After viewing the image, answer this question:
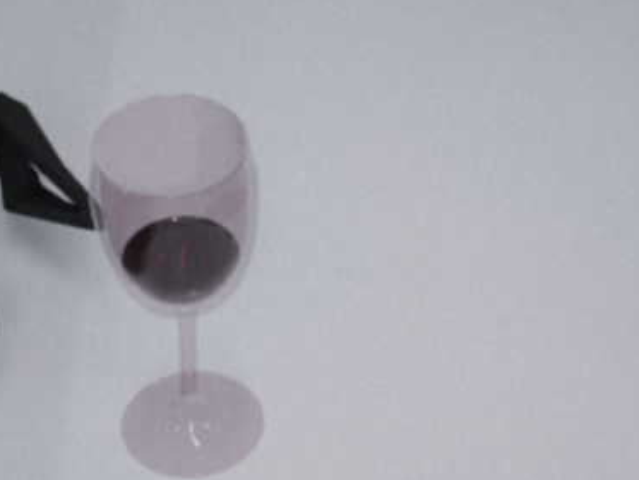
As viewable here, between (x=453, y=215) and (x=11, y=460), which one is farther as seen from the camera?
(x=453, y=215)

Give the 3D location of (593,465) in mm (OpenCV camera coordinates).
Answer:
(138, 113, 1329)

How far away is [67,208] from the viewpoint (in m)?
1.393

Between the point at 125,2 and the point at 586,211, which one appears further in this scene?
the point at 125,2

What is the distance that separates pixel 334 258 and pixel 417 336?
75 mm

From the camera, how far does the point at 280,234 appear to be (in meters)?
1.460

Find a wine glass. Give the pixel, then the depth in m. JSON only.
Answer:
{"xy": [170, 172], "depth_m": 1.284}

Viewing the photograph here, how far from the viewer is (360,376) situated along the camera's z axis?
137.9cm

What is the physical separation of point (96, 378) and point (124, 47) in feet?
0.897

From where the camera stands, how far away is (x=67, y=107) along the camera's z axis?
154.5cm

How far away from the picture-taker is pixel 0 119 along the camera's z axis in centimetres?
138.3

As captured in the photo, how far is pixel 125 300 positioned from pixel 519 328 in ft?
0.697

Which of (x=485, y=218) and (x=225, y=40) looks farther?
(x=225, y=40)

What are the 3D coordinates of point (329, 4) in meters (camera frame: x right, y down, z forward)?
(0.006, -0.143, 1.606)

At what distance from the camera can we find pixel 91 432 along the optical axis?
135.6cm

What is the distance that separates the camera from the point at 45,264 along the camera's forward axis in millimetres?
1448

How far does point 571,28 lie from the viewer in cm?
158.2

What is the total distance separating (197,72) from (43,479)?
0.324 m
